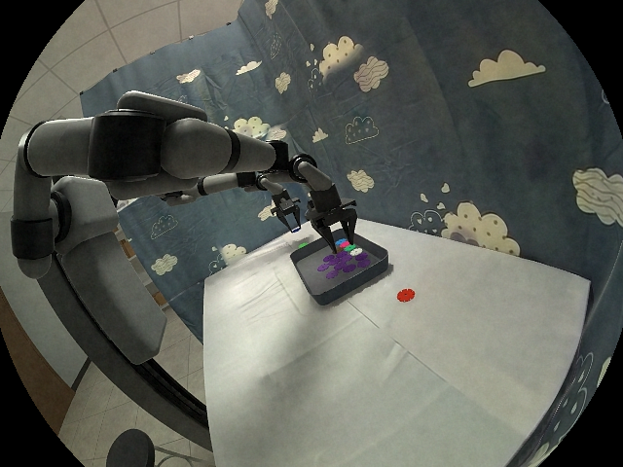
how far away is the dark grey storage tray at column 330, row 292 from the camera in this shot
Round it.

It's about 41 cm away.

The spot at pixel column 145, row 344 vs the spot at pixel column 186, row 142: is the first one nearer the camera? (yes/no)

No

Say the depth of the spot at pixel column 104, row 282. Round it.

Around 29 cm.

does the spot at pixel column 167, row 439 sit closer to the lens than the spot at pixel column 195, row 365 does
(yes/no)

Yes

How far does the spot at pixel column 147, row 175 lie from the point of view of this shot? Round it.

Depth: 17 cm.

